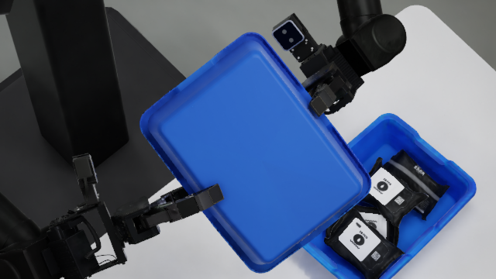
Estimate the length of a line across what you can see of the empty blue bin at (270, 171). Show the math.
Physical span ≈ 31.3 cm
Edge pixels: (193, 72), (319, 234)
Span in the image = √((319 - 193)² + (234 - 72)²) = 205 px
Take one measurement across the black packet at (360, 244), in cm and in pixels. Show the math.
Physical span ≈ 12.4 cm
Edge pixels: (336, 222), (386, 267)
Span in the image = √((386 - 336)² + (267 - 222)²) = 67 px
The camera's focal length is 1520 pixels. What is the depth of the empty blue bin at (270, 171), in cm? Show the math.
Depth = focal length · physical span / span in the image = 1520 · 31.3 / 205 = 232.1 cm
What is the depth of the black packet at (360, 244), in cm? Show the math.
Depth = focal length · physical span / span in the image = 1520 · 12.4 / 67 = 281.3 cm
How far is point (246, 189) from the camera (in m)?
2.290
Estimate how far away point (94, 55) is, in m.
3.125
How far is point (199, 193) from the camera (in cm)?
226.0
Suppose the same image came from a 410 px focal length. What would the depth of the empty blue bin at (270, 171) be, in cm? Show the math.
Depth = focal length · physical span / span in the image = 410 · 31.3 / 205 = 62.6 cm
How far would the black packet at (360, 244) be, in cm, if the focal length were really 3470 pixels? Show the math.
Depth = focal length · physical span / span in the image = 3470 · 12.4 / 67 = 642.2 cm
